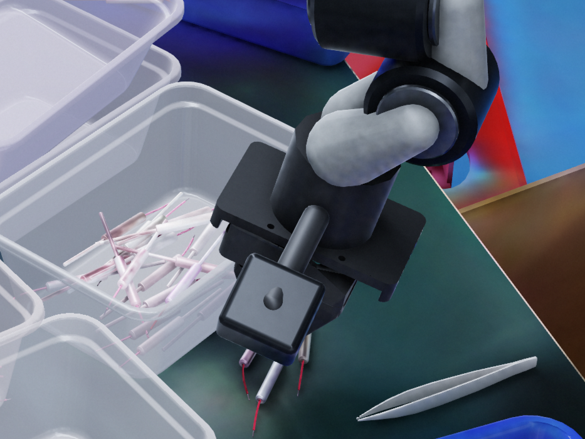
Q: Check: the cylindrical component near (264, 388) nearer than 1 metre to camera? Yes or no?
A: no
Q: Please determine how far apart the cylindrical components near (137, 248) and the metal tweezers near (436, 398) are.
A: Measured point to point, the cylindrical components near (137, 248) and the metal tweezers near (436, 398) are 0.21 metres apart.
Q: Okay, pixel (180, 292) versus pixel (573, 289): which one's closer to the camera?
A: From the camera's viewpoint, the closer of pixel (180, 292) and pixel (573, 289) is pixel (180, 292).
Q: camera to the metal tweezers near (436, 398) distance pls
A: The depth of the metal tweezers near (436, 398) is 1.37 metres.
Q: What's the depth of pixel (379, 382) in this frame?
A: In this image, the depth of pixel (379, 382) is roughly 1.39 metres.
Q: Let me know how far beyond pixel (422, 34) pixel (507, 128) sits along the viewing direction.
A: The distance from the camera to pixel (507, 128) exceeds that to pixel (422, 34) by 1.05 metres.
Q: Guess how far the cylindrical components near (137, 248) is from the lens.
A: The cylindrical components near (137, 248) lies at roughly 1.46 metres from the camera.
